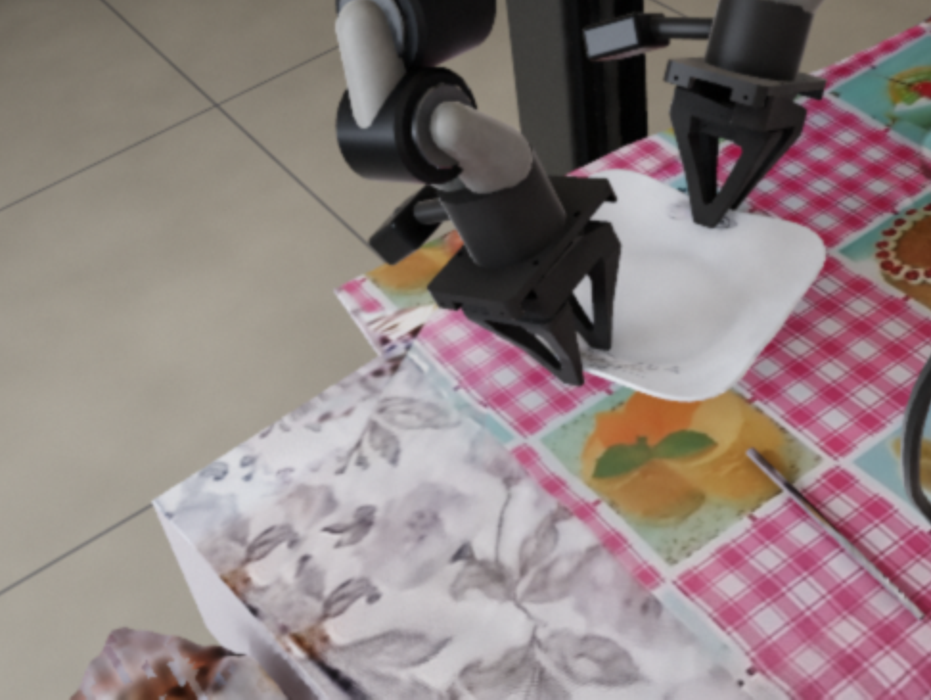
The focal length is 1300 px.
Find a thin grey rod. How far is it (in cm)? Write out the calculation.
Pixel: (809, 511)
Opposite edges: (749, 450), (922, 619)
Span in pixels = √((922 - 749)² + (619 - 450)²) = 242 px
True span ≈ 12.8 cm
Depth = focal length · true span / span in pixels = 1300 · 12.8 / 242 = 68.8 cm
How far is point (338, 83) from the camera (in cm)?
246.6
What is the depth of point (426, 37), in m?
0.62
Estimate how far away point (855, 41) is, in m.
2.28
